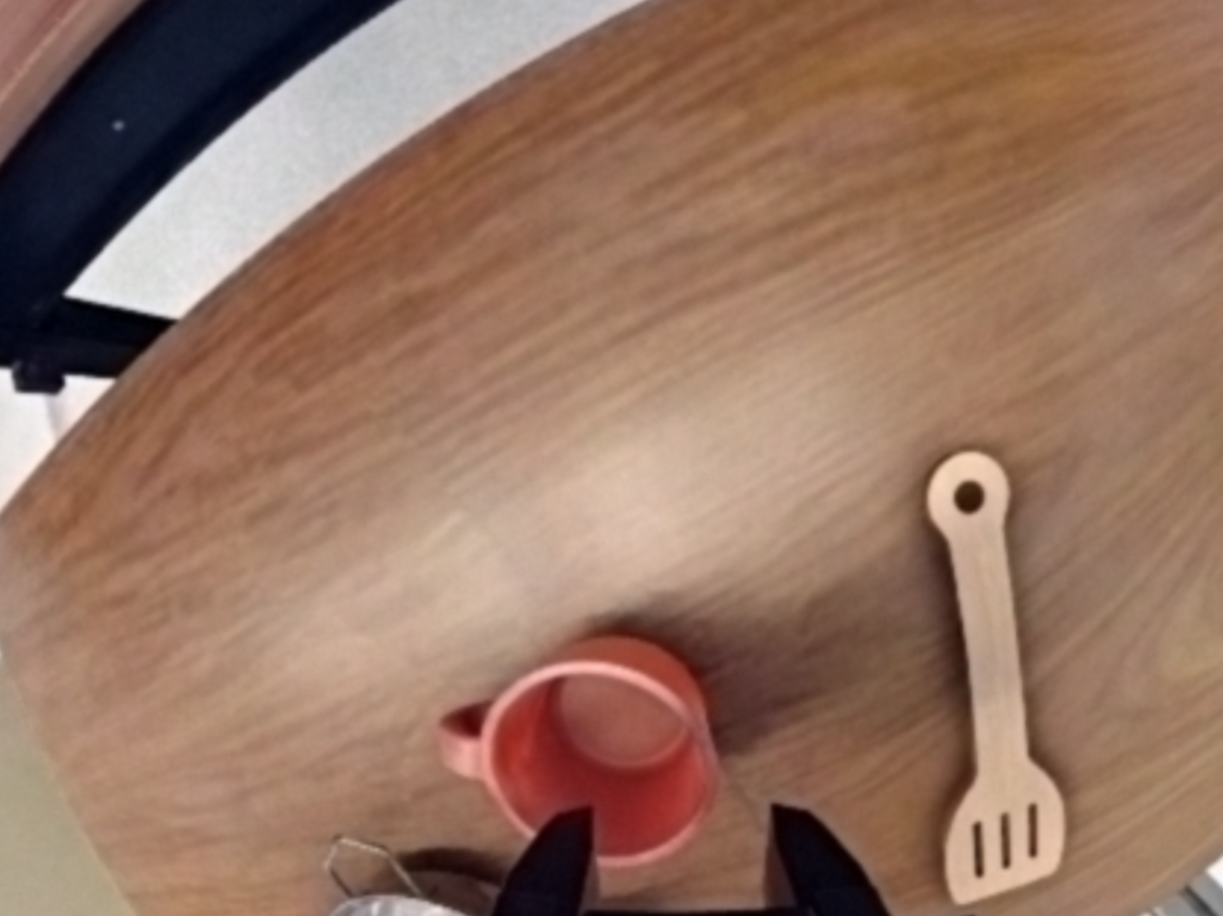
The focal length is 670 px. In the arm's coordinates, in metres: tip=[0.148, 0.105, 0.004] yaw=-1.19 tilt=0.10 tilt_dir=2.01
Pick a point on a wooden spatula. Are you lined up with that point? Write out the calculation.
Wooden spatula: pixel (994, 790)
Where the gripper would land: (694, 784)
Offset right in the image ≈ 0.092 m
Offset up in the image ≈ -0.021 m
Image right, in the arm's axes = (cos(yaw), sin(yaw)) = (cos(-1.19), sin(-1.19)) = (0.372, -0.928)
Image up, in the arm's axes = (-sin(yaw), cos(yaw)) = (0.928, 0.372)
Move = offset right × image right + offset up × image up = 0.092 × (0.372, -0.928) + (-0.021) × (0.928, 0.372) = (0.015, -0.093) m
Target = tip + move = (0.148, 0.105) + (0.015, -0.093) = (0.163, 0.012) m
Length of the move = √(0.015² + (-0.093)²) = 0.094 m
Lined up (within 0.02 m)? 0.094 ≥ 0.02, so no
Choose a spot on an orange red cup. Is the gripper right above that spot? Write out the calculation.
Orange red cup: pixel (553, 740)
Where the gripper would land: (694, 784)
Offset right in the image ≈ -0.043 m
Offset up in the image ≈ -0.001 m
Image right, in the arm's axes = (cos(yaw), sin(yaw)) = (cos(-1.19), sin(-1.19)) = (0.372, -0.928)
Image up, in the arm's axes = (-sin(yaw), cos(yaw)) = (0.928, 0.372)
Move = offset right × image right + offset up × image up = -0.043 × (0.372, -0.928) + (-0.001) × (0.928, 0.372) = (-0.017, 0.040) m
Target = tip + move = (0.148, 0.105) + (-0.017, 0.040) = (0.131, 0.145) m
Length of the move = √((-0.017)² + 0.040²) = 0.043 m
Lined up (within 0.02 m)? 0.043 ≥ 0.02, so no
